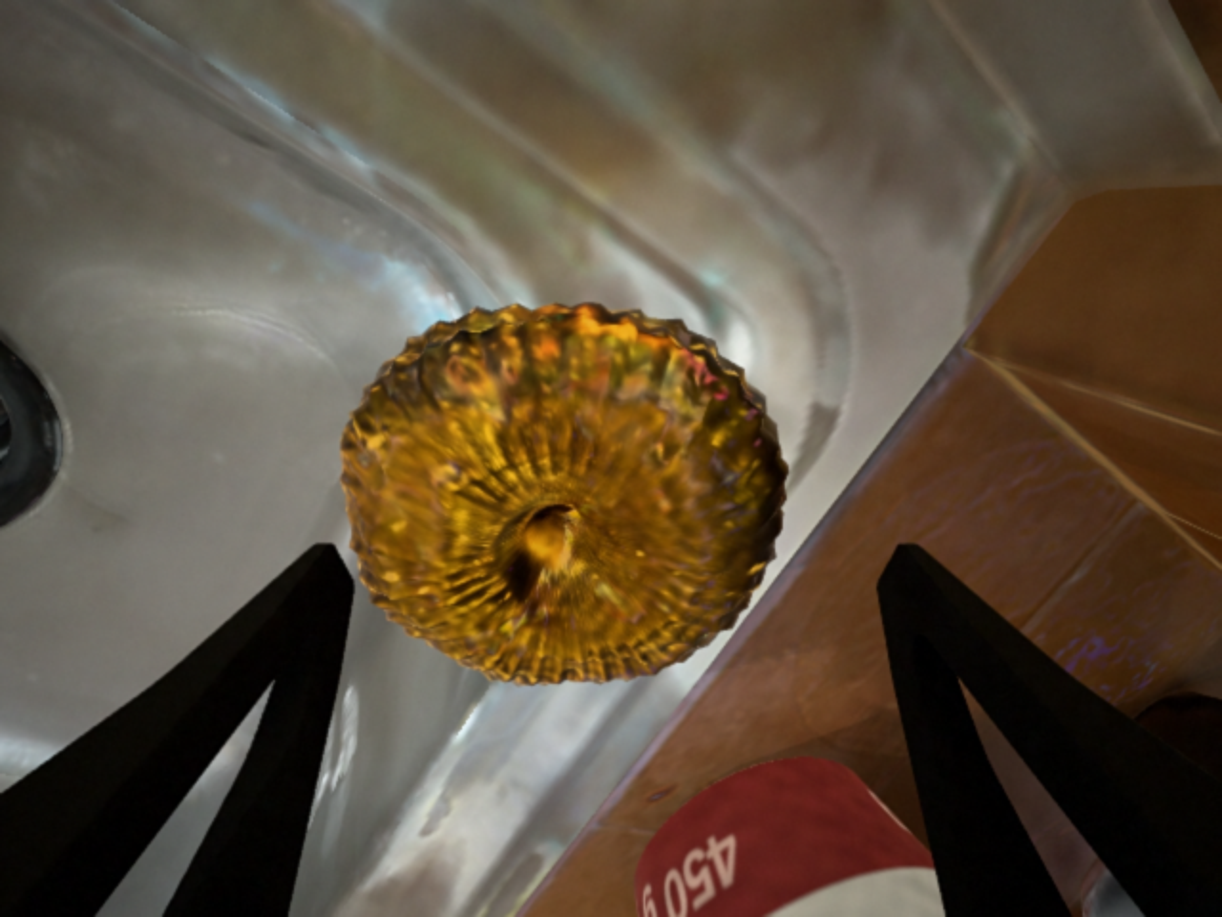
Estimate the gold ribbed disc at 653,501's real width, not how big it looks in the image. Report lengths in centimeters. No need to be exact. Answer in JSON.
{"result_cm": 8}
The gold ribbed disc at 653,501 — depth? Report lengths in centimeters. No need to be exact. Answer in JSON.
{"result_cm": 11}
